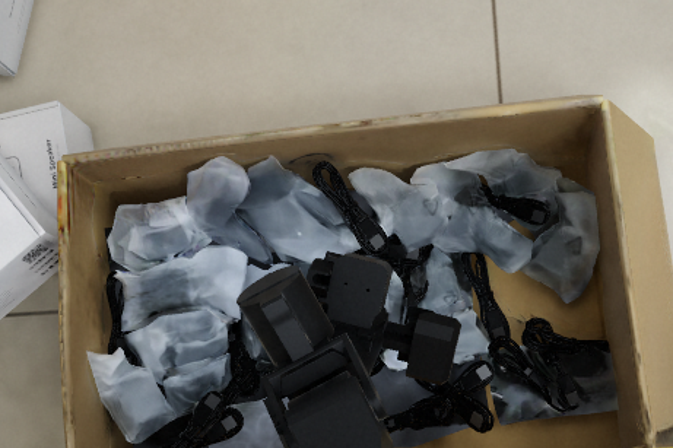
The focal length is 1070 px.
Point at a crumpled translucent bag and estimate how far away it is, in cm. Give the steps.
Pixel: (200, 286)
Opposite edges: (124, 291), (244, 282)
Span in the image = sqrt((244 - 124)**2 + (291 - 282)**2) = 120 px
Physical span ~ 11.1 cm
Depth = focal length * physical span / span in the image = 1070 * 11.1 / 120 = 99.0 cm
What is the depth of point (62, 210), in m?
0.955
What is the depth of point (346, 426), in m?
0.796
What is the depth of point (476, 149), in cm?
103.3
